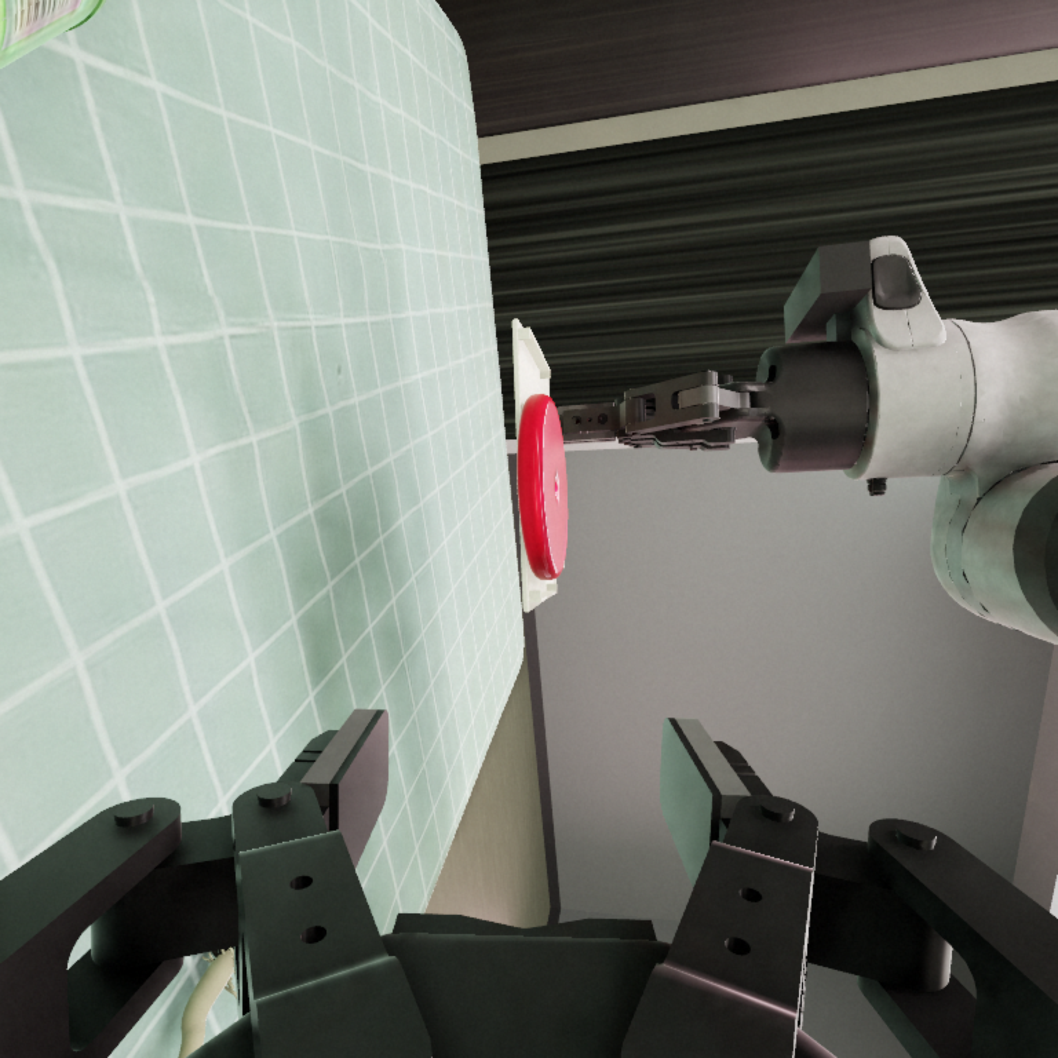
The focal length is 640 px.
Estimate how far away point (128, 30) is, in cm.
23.9
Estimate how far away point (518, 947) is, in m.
0.072
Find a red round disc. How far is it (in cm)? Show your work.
Location: (543, 471)
Edge pixels: (542, 393), (542, 579)
Size in the image = 579 - 393 = 186 px
Actual size ≈ 9.2 cm
Distance = focal length × actual size / size in the image = 640 × 9.2 / 186 = 31.7 cm
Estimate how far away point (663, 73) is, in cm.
93.6
